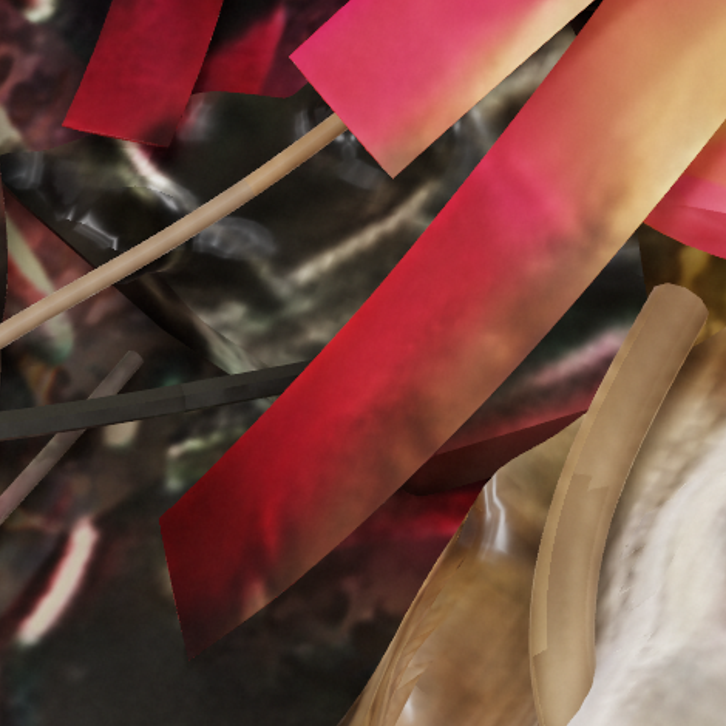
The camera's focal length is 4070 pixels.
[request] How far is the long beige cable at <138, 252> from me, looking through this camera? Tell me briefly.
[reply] About 68.3 cm.
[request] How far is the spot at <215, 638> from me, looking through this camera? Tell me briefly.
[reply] About 66.1 cm.
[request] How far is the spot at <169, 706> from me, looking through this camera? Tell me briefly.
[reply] About 67.3 cm.
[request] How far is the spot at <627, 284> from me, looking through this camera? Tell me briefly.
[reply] About 70.3 cm.
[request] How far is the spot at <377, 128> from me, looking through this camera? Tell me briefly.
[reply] About 61.4 cm.
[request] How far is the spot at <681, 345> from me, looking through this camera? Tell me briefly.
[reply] About 63.5 cm.
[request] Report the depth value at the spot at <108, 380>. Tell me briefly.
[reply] About 70.4 cm from the camera.
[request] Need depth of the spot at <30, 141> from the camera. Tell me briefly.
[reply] The depth is 73.8 cm.
